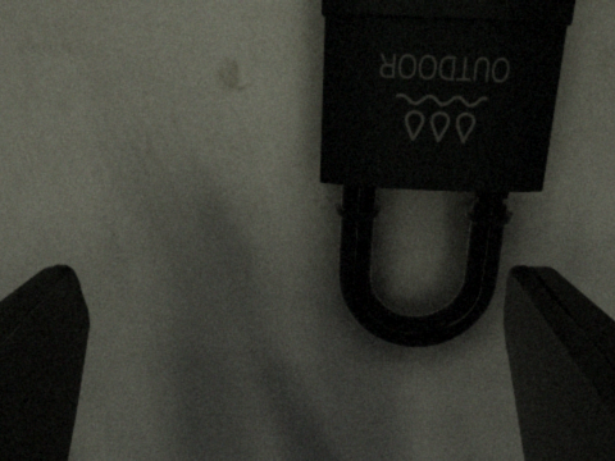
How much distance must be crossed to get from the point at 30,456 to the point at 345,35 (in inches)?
3.92

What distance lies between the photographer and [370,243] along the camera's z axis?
0.145 m

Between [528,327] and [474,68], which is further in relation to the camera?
[474,68]

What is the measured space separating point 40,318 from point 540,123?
11.0cm

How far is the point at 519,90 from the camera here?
12.5cm

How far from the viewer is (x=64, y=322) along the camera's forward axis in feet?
0.303

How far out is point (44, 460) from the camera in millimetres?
85

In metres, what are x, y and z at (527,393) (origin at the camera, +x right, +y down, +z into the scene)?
(0.035, 0.026, 0.088)

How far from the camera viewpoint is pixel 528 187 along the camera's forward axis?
0.132 metres

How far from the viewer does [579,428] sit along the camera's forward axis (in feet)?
0.228

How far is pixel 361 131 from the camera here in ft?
0.424

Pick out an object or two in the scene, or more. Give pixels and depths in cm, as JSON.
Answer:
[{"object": "black padlock", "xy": [469, 62], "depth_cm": 12.2}]

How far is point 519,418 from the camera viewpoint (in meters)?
0.093

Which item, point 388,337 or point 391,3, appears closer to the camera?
point 391,3

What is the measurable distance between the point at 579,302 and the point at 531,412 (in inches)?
0.77

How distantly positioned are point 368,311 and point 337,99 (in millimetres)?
57

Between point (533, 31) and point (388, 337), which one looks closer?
point (533, 31)

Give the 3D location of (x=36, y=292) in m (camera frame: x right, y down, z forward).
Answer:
(-0.040, 0.009, 0.085)
